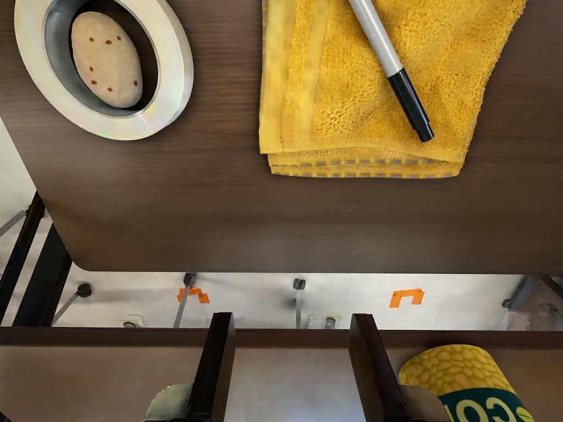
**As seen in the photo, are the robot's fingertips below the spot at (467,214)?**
Yes.

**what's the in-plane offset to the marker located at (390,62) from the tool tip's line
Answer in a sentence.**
Translate 67 mm to the right and 101 mm up.

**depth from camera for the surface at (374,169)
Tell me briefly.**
Maybe 246 mm.

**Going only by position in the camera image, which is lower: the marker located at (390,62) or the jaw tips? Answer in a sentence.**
In the camera image, the jaw tips appear lower than the marker located at (390,62).

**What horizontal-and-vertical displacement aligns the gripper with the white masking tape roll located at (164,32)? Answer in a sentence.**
The offset is 83 mm to the left and 120 mm up.

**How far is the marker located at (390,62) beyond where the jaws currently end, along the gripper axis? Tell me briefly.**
Still 121 mm.

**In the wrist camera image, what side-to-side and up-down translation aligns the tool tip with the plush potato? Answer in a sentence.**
I'd say 120 mm to the left and 111 mm up.

